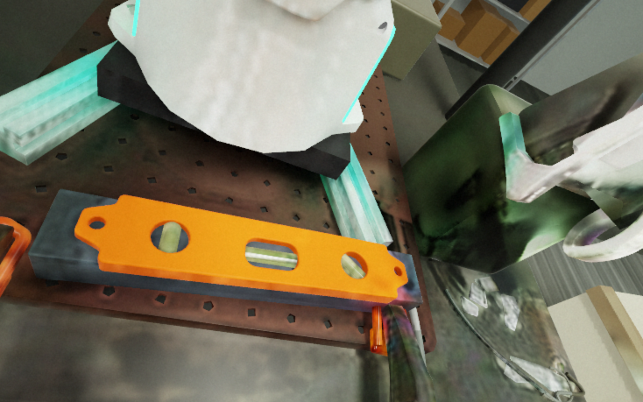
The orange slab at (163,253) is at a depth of 17.6 cm.
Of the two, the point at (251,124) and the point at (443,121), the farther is the point at (443,121).
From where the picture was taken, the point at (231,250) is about 19.4 cm away.
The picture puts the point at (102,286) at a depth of 18.3 cm.
